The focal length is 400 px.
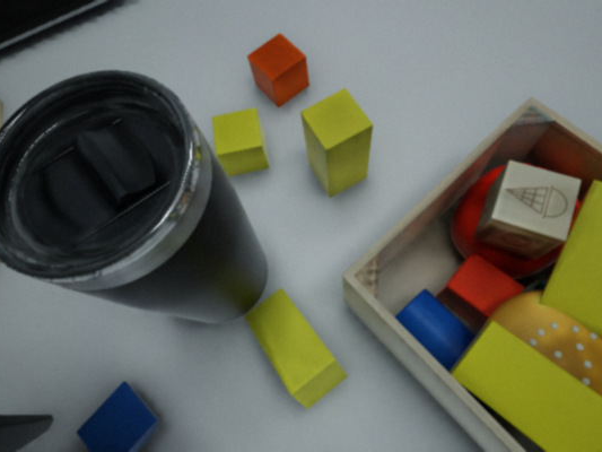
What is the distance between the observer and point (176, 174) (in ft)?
0.416

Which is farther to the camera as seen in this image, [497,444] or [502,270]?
[502,270]

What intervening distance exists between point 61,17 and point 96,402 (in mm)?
307

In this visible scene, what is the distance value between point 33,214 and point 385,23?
282 mm

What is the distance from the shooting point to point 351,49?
30.4 cm

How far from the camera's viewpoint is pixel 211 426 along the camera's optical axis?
0.730ft

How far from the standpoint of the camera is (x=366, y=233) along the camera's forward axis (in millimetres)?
252

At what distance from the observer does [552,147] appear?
8.10 inches

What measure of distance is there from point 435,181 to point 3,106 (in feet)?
1.122

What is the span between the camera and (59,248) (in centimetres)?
11.8

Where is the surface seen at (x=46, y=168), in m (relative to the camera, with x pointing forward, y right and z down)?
(0.130, -0.083, -0.019)

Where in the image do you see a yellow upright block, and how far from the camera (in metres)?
(332, 158), 0.217 metres

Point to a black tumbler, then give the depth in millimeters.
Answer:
(218, 238), 143 millimeters

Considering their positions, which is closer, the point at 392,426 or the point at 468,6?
the point at 392,426

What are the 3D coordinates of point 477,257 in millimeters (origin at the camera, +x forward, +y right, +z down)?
(206, 90, 16)

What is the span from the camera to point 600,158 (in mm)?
188

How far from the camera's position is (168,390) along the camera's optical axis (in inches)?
9.13

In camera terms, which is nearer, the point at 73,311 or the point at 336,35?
the point at 73,311

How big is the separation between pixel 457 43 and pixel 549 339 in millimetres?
219

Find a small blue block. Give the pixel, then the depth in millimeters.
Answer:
(131,418), 213 millimeters
